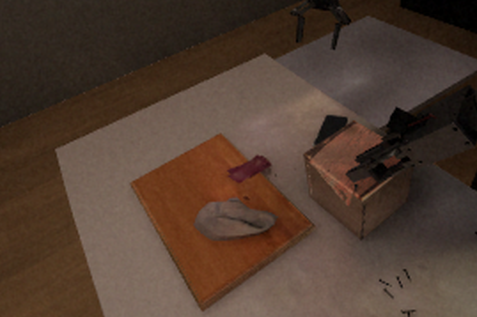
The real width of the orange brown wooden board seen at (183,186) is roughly 0.289m.
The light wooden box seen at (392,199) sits 0.719m from the camera.
